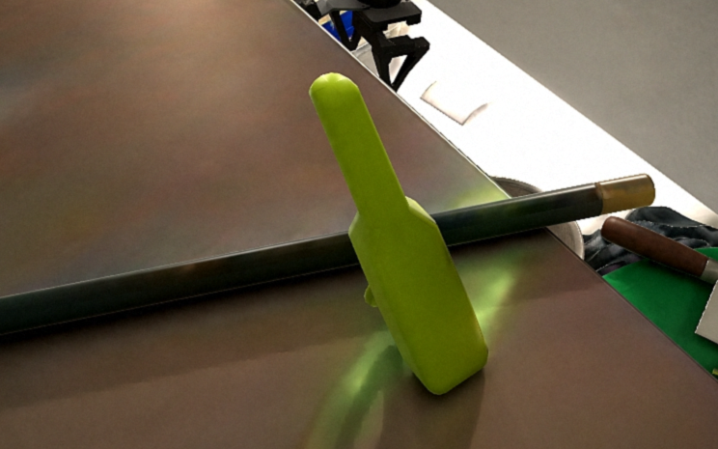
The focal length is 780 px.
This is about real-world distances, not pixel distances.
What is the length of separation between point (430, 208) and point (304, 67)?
0.360ft

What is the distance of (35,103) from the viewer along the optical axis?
37.7 cm

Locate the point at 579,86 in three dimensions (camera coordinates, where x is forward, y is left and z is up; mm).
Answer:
(2199, -627, 392)

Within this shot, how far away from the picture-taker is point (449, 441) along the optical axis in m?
0.248

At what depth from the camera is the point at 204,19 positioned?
0.411 metres

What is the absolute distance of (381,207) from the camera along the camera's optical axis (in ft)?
0.721

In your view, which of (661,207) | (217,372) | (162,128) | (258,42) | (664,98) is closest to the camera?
(217,372)

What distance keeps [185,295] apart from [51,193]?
0.091m

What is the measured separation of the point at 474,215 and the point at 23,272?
0.574 ft

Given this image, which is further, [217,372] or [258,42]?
[258,42]

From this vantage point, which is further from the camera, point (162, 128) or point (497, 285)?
point (162, 128)

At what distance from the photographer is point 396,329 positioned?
243 millimetres

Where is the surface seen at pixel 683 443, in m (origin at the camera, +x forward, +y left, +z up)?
(0.240, -0.101, -0.069)

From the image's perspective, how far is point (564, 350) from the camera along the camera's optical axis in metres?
0.265

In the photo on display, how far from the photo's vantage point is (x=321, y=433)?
25.4cm

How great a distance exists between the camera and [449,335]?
0.246m

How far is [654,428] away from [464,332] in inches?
2.65

